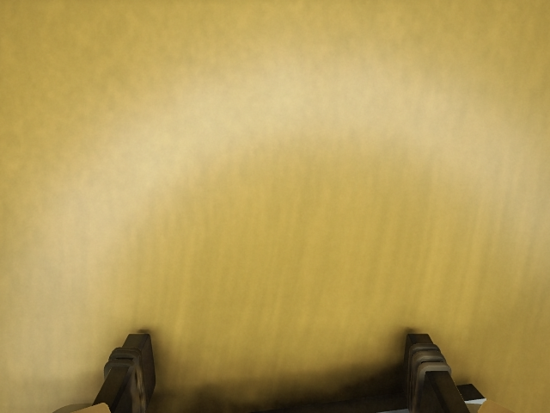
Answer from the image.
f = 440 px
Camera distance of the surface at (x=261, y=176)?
5.7 in.

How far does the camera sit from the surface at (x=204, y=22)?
5.5 in.

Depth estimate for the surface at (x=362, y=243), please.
5.8 in.

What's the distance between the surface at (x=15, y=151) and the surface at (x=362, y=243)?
4.6 in.

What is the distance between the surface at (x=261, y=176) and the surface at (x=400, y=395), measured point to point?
3.5 in.

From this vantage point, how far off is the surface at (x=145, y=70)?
5.6 in.

